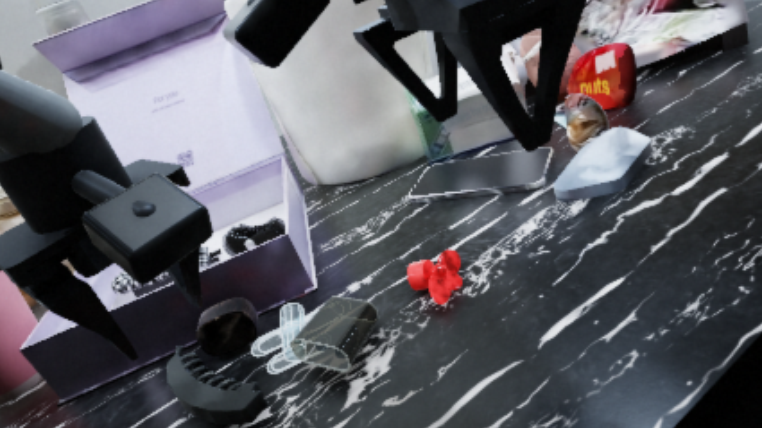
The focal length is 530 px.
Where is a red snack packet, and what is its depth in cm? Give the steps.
Location: (596, 67)
Opposite edges: (570, 77), (636, 77)
Apparent size = 636 - 570 = 66 px
Real size ~ 7.6 cm
Depth = focal length * real size / apparent size = 530 * 7.6 / 66 = 61.0 cm
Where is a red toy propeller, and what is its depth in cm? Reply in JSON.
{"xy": [427, 274], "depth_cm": 39.8}
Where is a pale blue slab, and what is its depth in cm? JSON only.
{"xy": [612, 151], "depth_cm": 47.4}
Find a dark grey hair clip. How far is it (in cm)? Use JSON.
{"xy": [248, 400], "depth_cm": 34.4}
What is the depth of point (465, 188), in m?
0.52
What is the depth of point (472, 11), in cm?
21.2
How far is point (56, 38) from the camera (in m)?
0.65
